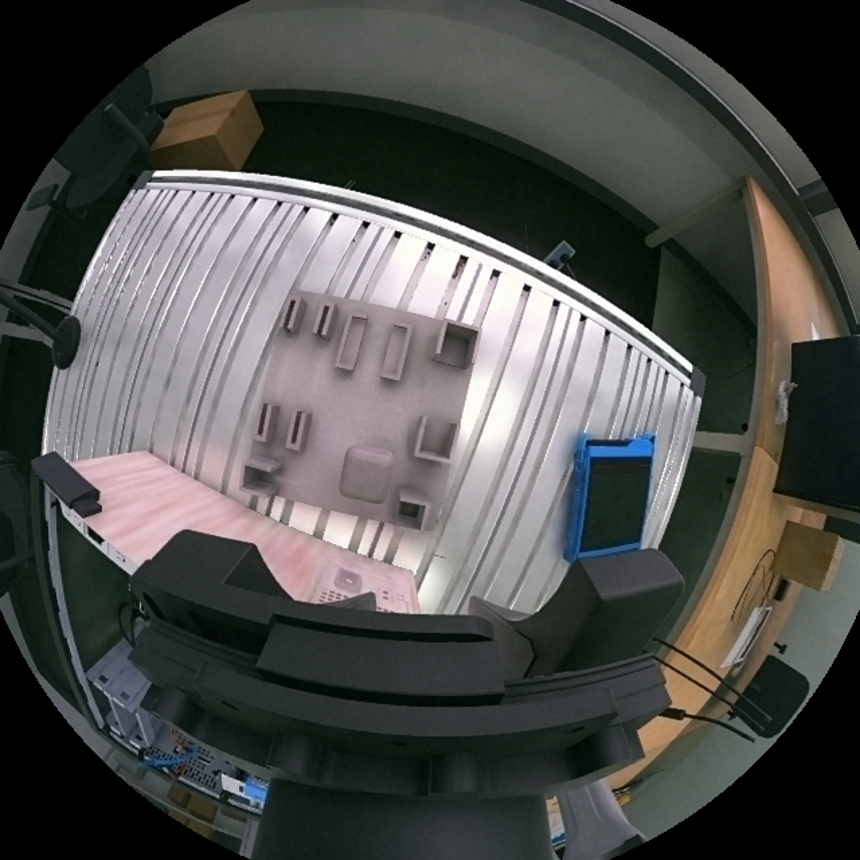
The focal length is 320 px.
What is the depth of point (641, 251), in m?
1.213
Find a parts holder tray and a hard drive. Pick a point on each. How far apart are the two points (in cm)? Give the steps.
Parts holder tray: pixel (355, 438), depth ≈ 31.3 cm
Hard drive: pixel (612, 464), depth ≈ 32.6 cm
Difference across the image ≈ 28.4 cm
Depth difference = 32.6 - 31.3 = 1.3 cm
Straight-line distance = √(difference across the image² + depth difference²) = √(28.4² + 1.3²) = 28.4 cm
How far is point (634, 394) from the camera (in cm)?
35.5
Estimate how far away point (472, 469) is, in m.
0.332
